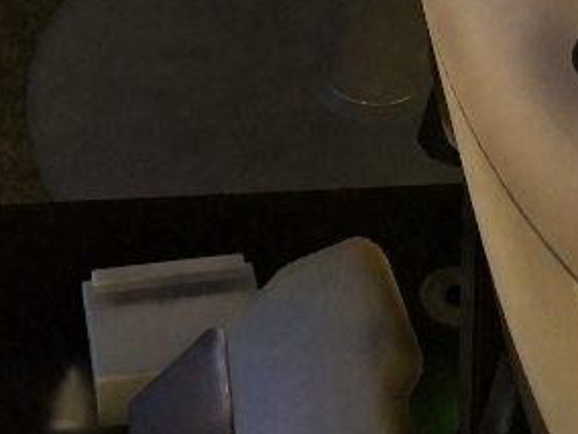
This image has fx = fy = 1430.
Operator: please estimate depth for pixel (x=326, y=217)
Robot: 38 cm
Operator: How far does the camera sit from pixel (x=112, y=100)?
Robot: 146 cm
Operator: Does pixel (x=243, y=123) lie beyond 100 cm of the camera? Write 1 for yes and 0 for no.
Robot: 1
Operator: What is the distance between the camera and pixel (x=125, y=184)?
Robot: 139 cm
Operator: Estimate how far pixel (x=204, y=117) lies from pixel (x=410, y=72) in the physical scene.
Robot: 21 cm
